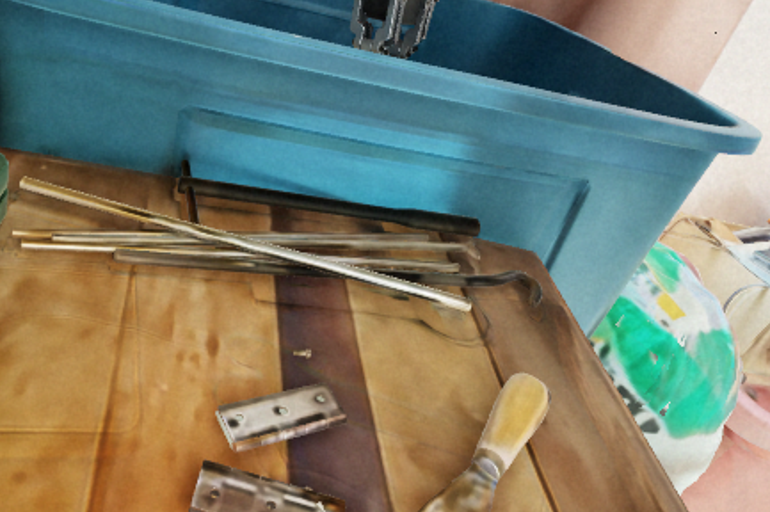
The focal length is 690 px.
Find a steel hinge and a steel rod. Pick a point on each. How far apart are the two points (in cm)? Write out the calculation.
Steel hinge: pixel (296, 413), depth ≈ 34.2 cm
Steel rod: pixel (338, 267), depth ≈ 43.5 cm
Difference across the image ≈ 7.1 cm
Depth difference = 43.5 - 34.2 = 9.3 cm
Distance = √(difference across the image² + depth difference²) = √(7.1² + 9.3²) = 11.7 cm
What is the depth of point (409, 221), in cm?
52.2
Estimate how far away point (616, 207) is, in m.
0.58
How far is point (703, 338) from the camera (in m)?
0.84
